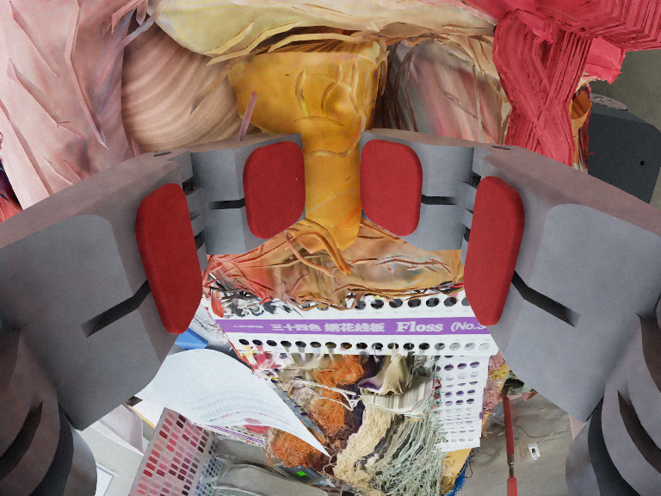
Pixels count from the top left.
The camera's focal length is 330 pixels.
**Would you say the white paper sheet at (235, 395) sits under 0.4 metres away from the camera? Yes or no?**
no

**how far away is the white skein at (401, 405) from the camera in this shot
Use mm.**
283 millimetres

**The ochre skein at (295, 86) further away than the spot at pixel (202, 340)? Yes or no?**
no

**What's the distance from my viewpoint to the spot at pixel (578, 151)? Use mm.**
180 millimetres

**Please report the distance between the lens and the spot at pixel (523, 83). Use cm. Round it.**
9 centimetres

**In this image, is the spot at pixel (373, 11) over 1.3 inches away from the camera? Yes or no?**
yes

